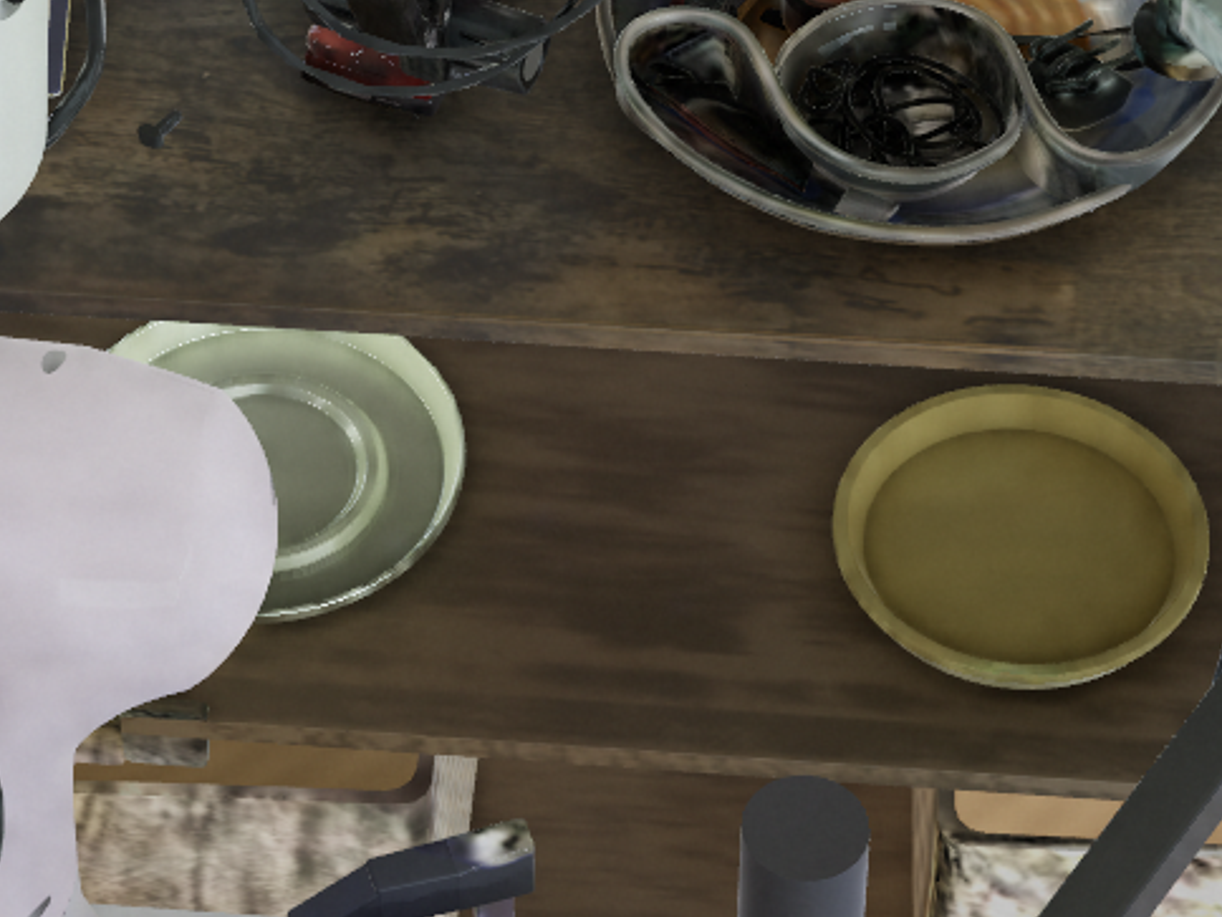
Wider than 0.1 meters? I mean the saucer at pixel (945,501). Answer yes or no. yes
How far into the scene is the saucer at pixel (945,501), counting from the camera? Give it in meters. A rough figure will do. 2.5 meters
